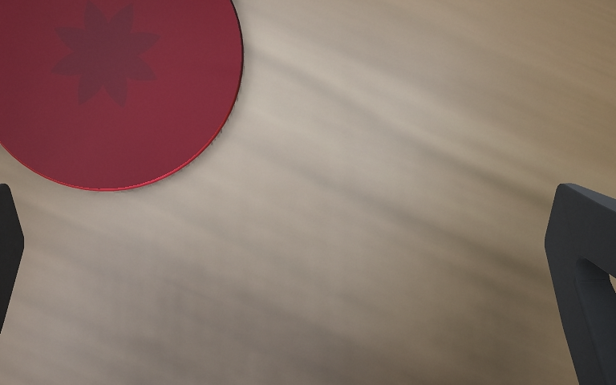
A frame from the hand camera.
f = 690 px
Where along the depth axis is point (18,102), counting from the camera, in millimeters? Spell it out. Answer: two hundred twenty-seven millimetres
From this vantage point, how far off is point (424,69), in millimeters? Spell it out. Answer: two hundred thirty-three millimetres
camera to point (407,239) distance pls
Use millimeters. Spell it out. Answer: two hundred thirty millimetres
What's the z-distance of point (564,38) from the camera, in millimeters? Spell it out. Answer: two hundred thirty-four millimetres
In this photo, does point (59,6) lie less than 490 millimetres from the point the shot was taken from? Yes or no? Answer: yes
Tell me the distance from the viewpoint to point (27,113). Use millimeters. Spell it out. Answer: two hundred twenty-six millimetres
Find the distance between point (564,38) and point (18,102). Use millimeters. Spell it out. Answer: one hundred eighty-four millimetres
